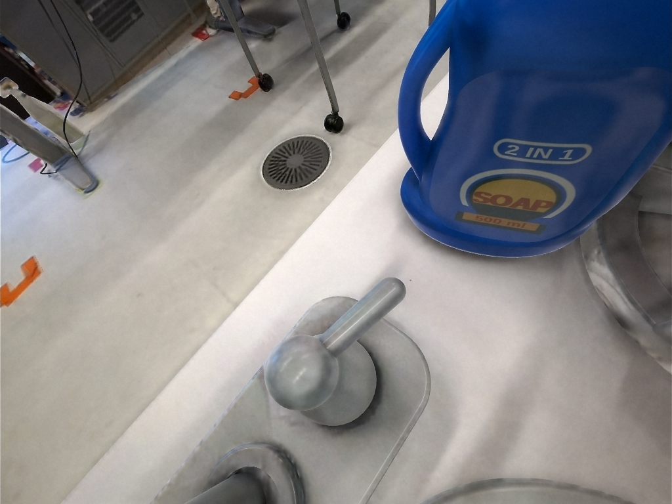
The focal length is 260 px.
Estimate the real-world distance between the tap knob seen at (302, 375) and point (437, 332).
3.1 inches
3 inches — is point (437, 332) closer than that to the camera?
No
Distance of the tap knob seen at (302, 375) from the lens?
2.1 inches
Give me the range from the camera to point (227, 448).
3.7 inches
How far off is point (409, 289) from whoever took this picture?
4.9 inches
